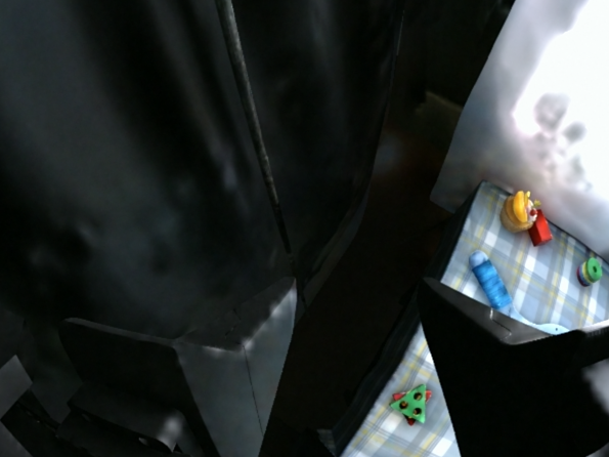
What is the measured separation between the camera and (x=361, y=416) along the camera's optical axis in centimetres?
35.3

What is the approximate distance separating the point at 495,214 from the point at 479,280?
142 millimetres

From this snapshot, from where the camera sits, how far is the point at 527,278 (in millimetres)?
387

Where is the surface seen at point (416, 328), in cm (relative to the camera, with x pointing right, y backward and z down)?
(16.3, -39.0, 14.6)

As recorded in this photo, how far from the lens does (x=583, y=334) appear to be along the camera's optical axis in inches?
1.13

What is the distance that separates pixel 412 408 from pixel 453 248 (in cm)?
25.8

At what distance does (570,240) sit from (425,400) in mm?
421

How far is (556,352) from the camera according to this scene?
0.034 meters

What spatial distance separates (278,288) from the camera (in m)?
0.092

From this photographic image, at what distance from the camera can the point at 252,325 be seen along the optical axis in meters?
0.066

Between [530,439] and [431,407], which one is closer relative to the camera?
[530,439]

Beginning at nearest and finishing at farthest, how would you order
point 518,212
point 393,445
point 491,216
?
1. point 393,445
2. point 518,212
3. point 491,216

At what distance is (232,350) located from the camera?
0.173 ft

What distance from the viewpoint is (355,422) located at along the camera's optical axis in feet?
1.182

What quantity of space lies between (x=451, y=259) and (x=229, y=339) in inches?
17.23

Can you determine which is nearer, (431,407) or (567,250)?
(431,407)

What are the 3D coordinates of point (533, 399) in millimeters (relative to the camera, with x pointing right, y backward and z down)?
(44, -37, 33)
